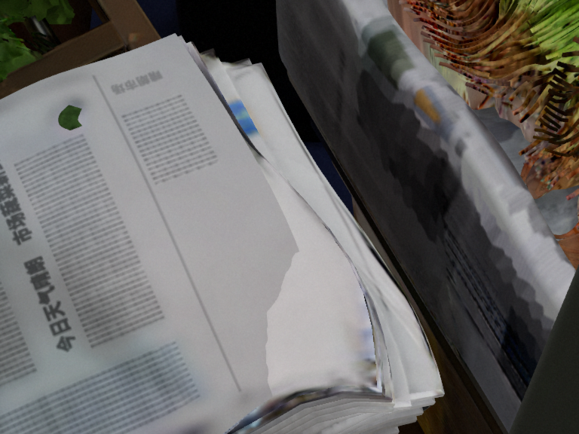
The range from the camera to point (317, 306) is 4 ft.
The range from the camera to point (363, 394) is 4 ft.
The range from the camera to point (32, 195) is 4 ft.
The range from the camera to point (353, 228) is 4 ft.
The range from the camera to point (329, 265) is 4 ft.
